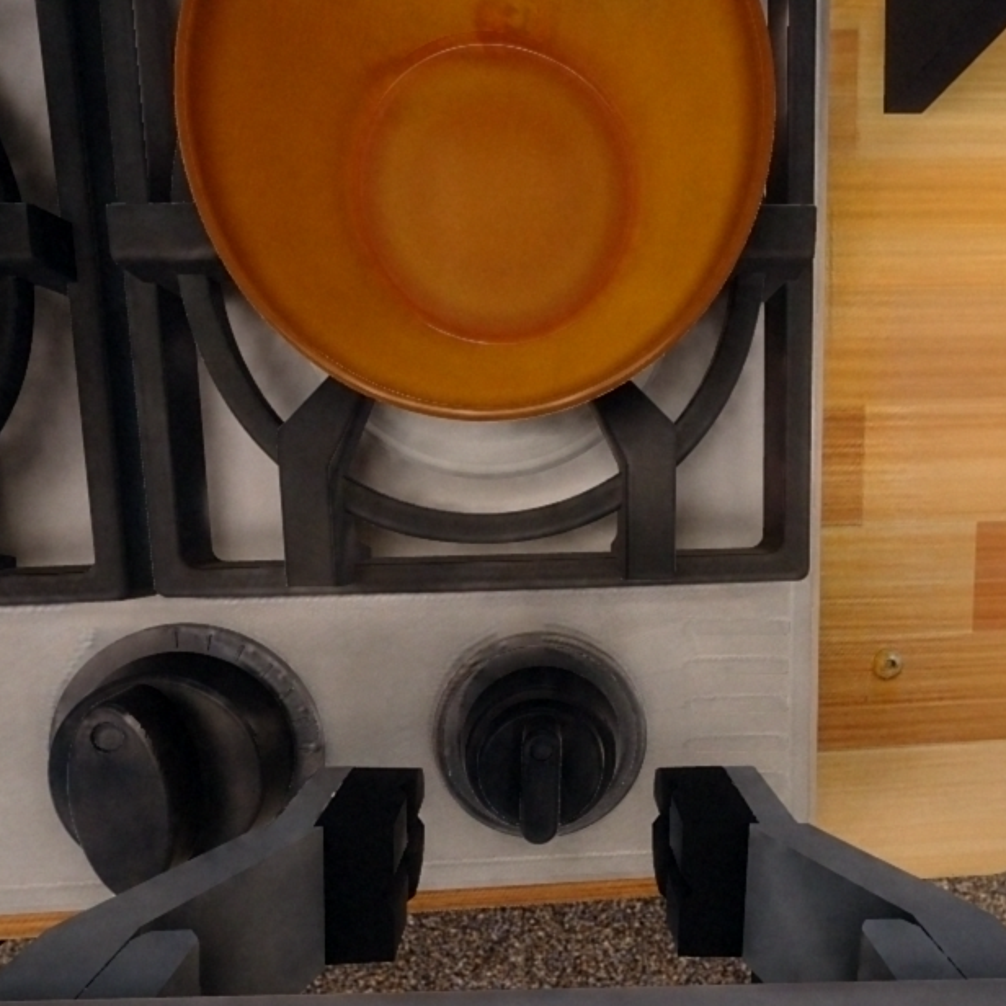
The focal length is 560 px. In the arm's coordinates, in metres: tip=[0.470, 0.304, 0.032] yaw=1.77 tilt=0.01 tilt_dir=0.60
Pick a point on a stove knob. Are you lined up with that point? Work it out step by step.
Stove knob: at (518, 747)
Spot straight below the gripper: (540, 743)
Gap right in the picture ≈ -0.005 m
Gap up in the picture ≈ -0.004 m
Picture right, in the arm's axes = (cos(yaw), sin(yaw)) = (cos(1.77), sin(1.77)) = (-0.198, 0.980)
Picture up, in the arm's axes = (-sin(yaw), cos(yaw)) = (-0.980, -0.198)
Move = gap right × picture right + gap up × picture up = -0.005 × (-0.198, 0.980) + (-0.004) × (-0.980, -0.198) = (0.005, -0.004) m
Goal = tip + move = (0.470, 0.304) + (0.005, -0.004) = (0.475, 0.300) m
Length of the move = √(0.005² + (-0.004)²) = 0.006 m
Lined up (within 0.02 m)? 0.006 < 0.02, so yes
